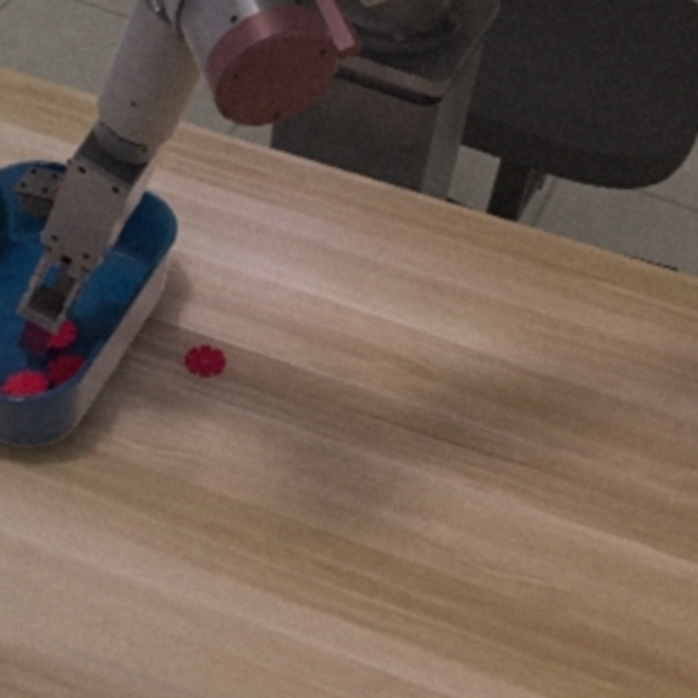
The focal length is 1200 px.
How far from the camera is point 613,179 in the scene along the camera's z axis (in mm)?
1641

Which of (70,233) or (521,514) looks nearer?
(70,233)

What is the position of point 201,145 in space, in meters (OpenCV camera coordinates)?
(-0.135, -0.184, 1.105)

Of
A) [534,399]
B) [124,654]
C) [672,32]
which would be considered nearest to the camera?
[124,654]

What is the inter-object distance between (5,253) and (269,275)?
0.708ft

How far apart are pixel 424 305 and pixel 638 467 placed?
0.716 feet

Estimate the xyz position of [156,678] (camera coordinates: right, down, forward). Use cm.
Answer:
(-12.1, 20.7, 73.2)

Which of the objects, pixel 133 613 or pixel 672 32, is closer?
pixel 133 613

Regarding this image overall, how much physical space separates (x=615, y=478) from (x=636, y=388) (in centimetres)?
9.7

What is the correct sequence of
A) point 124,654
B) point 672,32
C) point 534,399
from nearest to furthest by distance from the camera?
1. point 124,654
2. point 534,399
3. point 672,32

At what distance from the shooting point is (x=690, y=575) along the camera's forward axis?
84.0cm

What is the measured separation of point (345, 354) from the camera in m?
0.95

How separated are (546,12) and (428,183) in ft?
2.43

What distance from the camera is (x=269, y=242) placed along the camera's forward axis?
1.03m

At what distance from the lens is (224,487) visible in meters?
0.84

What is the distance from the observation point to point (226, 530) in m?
0.82

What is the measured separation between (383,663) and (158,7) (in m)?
0.42

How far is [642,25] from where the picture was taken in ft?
6.02

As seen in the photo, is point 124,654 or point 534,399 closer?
point 124,654

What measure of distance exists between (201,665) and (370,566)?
139 millimetres

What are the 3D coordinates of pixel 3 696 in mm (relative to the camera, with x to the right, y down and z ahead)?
(-213, 214, 709)

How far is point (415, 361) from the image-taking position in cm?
95.0

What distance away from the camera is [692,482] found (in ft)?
2.95
